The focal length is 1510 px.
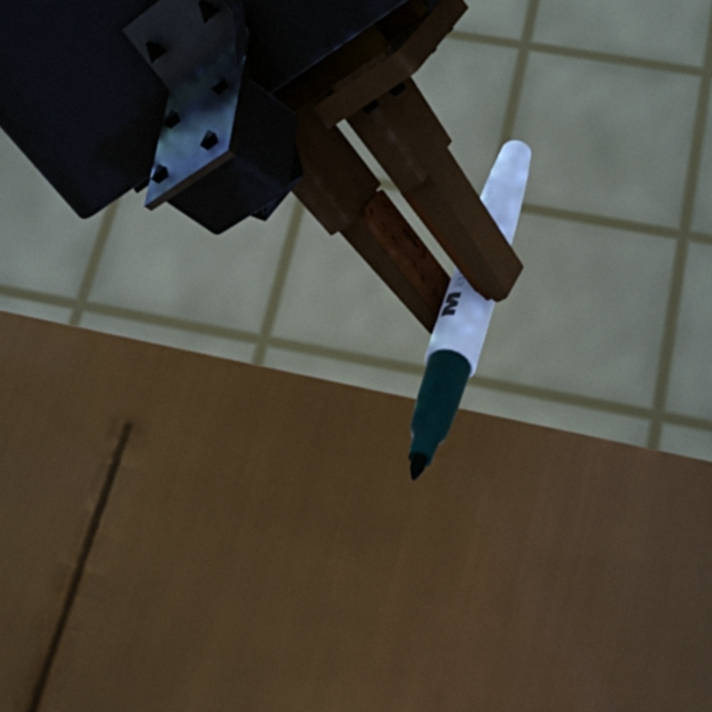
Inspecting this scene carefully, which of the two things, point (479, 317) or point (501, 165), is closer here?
point (479, 317)

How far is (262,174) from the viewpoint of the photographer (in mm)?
310

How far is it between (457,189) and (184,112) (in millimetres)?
69

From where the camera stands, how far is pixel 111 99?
0.349 meters

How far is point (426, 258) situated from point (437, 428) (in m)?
0.055

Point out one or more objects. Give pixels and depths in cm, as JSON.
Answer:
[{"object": "green marker", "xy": [462, 320], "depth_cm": 35.5}]

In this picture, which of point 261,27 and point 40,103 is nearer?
point 261,27

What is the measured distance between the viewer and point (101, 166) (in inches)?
14.25

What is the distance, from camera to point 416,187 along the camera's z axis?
351 mm

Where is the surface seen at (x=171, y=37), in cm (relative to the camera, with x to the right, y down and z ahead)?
(-4.0, -7.0, 32.9)

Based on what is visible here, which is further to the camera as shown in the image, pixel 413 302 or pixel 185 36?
pixel 413 302

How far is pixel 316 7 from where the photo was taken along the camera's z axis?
31.6 centimetres

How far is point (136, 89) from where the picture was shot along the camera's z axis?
345 millimetres

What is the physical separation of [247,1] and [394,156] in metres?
0.050

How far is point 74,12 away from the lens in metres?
0.339

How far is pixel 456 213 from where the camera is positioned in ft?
1.155

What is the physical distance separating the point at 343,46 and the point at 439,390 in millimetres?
79

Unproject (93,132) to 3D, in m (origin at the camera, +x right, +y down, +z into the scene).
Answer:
(-0.062, -0.053, 0.357)
